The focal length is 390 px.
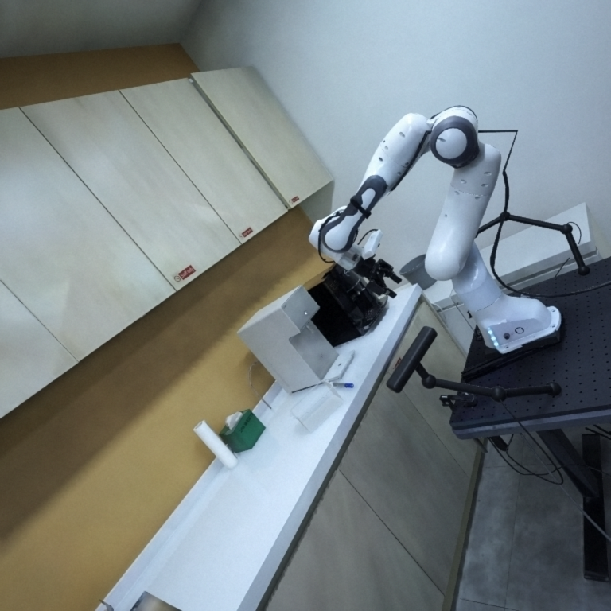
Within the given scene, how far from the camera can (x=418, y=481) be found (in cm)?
145.3

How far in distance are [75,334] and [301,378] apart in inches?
34.69

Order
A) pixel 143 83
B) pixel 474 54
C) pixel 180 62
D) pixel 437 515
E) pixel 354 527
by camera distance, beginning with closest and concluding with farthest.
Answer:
pixel 354 527, pixel 437 515, pixel 474 54, pixel 143 83, pixel 180 62

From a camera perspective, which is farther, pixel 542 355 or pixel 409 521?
pixel 409 521

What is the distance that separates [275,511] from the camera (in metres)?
1.106

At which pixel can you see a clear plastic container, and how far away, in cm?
(324, 399), 137.0 cm

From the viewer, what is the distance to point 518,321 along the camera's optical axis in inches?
44.03

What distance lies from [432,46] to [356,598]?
2153mm

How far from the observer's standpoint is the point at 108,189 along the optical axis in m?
1.369

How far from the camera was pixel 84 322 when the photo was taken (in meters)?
1.171

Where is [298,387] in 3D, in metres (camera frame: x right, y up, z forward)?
(-0.030, -0.366, 1.730)

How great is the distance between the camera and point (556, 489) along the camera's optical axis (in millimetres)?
1553

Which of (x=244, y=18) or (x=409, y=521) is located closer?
(x=409, y=521)

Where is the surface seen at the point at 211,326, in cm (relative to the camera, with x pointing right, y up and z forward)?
(-44.0, -9.8, 181.9)

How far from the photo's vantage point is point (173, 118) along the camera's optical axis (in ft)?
5.526

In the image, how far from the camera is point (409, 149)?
3.261ft

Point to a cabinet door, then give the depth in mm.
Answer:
(89,286), 1216 mm

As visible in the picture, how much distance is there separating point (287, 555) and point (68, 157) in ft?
4.656

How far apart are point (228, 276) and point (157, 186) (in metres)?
0.597
